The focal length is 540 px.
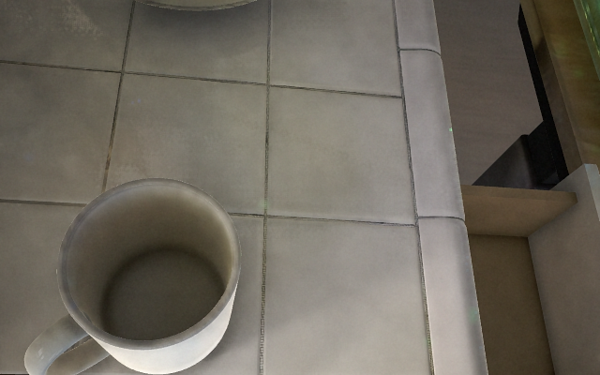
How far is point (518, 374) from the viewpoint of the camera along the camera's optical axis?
0.553m

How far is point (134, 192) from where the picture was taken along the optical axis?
273 millimetres

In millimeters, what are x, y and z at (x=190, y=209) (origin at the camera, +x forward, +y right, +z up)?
(292, -59, -12)

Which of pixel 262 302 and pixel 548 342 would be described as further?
pixel 548 342

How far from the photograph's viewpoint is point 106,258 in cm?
31.2

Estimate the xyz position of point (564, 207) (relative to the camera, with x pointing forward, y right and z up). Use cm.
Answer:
(55.2, 27.0, -2.1)

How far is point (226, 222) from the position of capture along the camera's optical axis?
0.876 feet

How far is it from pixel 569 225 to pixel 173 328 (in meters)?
0.418

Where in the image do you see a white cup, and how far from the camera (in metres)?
(126,261), 0.339 metres

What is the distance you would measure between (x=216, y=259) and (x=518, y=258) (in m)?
0.412

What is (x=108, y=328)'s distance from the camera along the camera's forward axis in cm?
32.3

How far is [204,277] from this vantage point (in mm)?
348

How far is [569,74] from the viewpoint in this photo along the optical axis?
704 mm

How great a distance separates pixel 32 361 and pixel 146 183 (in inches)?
3.80

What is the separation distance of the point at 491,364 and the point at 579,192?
195mm

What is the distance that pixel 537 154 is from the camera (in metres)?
0.780

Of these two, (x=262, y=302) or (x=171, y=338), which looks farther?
(x=262, y=302)

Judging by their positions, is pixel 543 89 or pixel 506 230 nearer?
pixel 506 230
